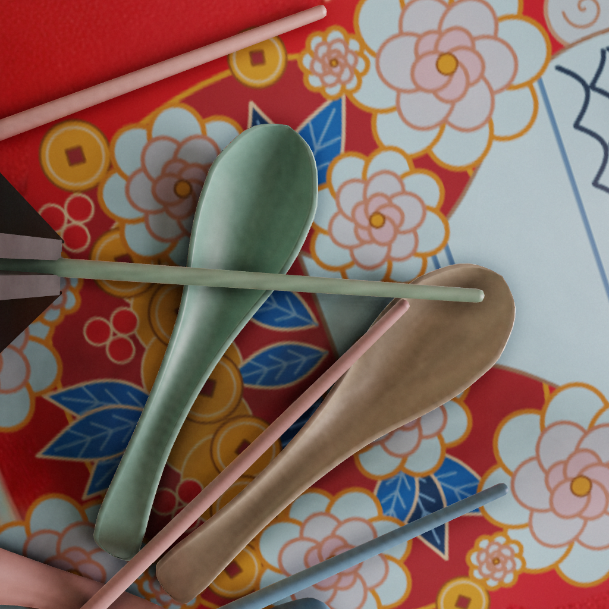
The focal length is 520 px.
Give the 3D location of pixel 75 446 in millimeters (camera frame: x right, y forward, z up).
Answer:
(-78, 176, -48)

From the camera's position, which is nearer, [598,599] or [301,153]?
[301,153]

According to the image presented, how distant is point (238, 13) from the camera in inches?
6.62

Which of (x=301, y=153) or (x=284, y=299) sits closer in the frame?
(x=301, y=153)

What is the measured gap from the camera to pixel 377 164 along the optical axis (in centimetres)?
17.3

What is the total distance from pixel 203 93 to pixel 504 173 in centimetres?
10.3

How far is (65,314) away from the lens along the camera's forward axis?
0.173 m

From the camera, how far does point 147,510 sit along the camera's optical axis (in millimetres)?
162

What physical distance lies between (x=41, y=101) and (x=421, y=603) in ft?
0.703

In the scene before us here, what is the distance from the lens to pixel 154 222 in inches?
6.77

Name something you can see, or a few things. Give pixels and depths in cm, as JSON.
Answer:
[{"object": "pink chopstick", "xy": [270, 30], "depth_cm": 16.5}, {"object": "green spoon", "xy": [247, 227], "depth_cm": 17.0}, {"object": "green chopstick", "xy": [150, 273], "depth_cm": 14.9}, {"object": "blue chopstick", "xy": [313, 571], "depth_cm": 16.5}]

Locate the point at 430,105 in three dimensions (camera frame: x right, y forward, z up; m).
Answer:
(0.042, 0.172, 0.066)

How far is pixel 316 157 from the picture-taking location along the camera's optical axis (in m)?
0.172

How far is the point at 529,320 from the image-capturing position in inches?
7.00

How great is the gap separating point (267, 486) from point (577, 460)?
10.9cm

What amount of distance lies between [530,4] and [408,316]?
11.0 centimetres

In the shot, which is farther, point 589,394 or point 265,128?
point 589,394

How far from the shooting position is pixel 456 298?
145 millimetres
